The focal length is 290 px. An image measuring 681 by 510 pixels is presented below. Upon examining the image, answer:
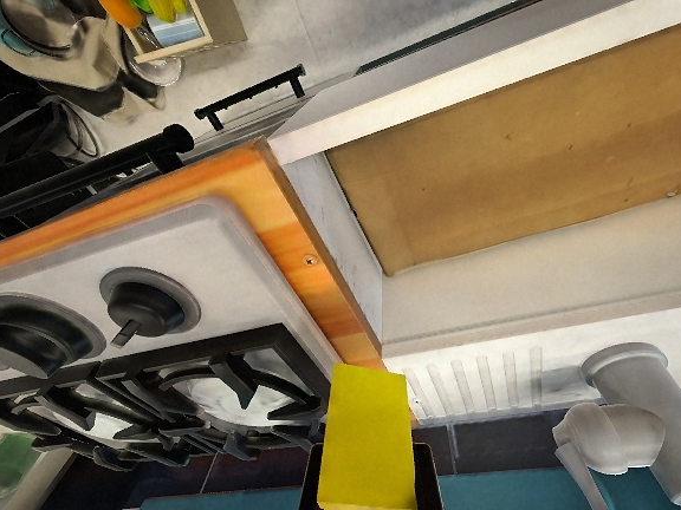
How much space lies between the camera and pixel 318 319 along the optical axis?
7.30 inches

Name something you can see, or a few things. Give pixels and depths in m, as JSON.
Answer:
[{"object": "stove knob", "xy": [157, 309], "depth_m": 0.156}, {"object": "yellow block", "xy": [364, 401], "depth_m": 0.096}]

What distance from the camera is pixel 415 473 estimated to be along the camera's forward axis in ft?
0.273

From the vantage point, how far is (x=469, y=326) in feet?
0.641

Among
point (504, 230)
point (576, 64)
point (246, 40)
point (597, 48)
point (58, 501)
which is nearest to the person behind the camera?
point (597, 48)

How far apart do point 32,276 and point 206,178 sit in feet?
0.377

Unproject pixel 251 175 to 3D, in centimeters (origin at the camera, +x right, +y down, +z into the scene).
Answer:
(-3.7, -3.5, 13.1)

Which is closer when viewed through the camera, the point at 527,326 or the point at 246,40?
the point at 527,326

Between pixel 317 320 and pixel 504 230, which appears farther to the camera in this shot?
pixel 504 230

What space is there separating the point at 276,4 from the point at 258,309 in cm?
61.6

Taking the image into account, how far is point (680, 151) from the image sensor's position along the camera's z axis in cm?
17.5

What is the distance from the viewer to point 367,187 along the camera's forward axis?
21.4 centimetres

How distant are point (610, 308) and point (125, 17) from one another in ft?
2.216

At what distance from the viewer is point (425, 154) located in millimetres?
197

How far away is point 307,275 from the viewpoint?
0.163 meters

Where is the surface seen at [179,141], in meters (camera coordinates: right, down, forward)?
(-0.095, -0.069, 0.188)

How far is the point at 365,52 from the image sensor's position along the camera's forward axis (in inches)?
21.99

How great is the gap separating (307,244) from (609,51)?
204mm
